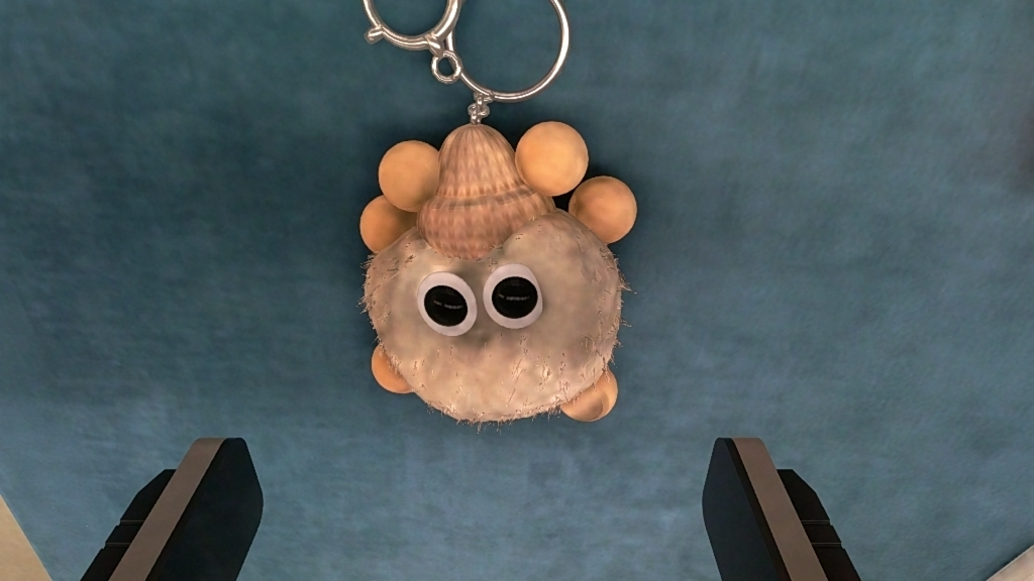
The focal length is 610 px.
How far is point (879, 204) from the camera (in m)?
0.16
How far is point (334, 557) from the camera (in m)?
0.25
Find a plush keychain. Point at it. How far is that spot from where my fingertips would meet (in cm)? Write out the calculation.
Where the fingertips would meet: at (483, 446), depth ≈ 11.9 cm
Plush keychain: at (473, 343), depth ≈ 15.0 cm
Forward = object depth - fingertip depth = 15.0 - 11.9 = 3.1 cm
Right of the fingertips ≈ -0.4 cm
Down from the fingertips ≈ -1.7 cm
Distance = √(forward² + right² + down²) = √(3.1² + (-0.4)² + (-1.7)²) = 3.6 cm
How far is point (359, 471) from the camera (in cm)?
22.0
